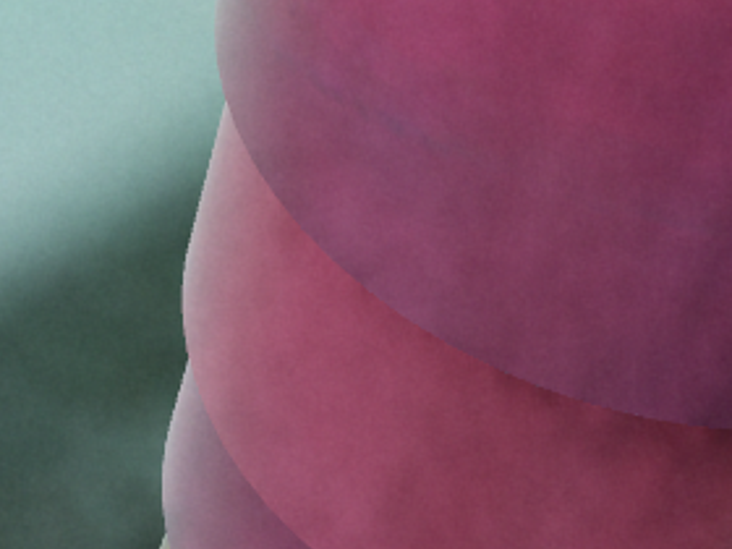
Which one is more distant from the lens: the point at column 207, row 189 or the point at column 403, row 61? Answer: point at column 207, row 189
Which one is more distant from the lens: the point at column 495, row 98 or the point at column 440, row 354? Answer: point at column 440, row 354
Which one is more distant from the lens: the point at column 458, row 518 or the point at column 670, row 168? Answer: point at column 458, row 518
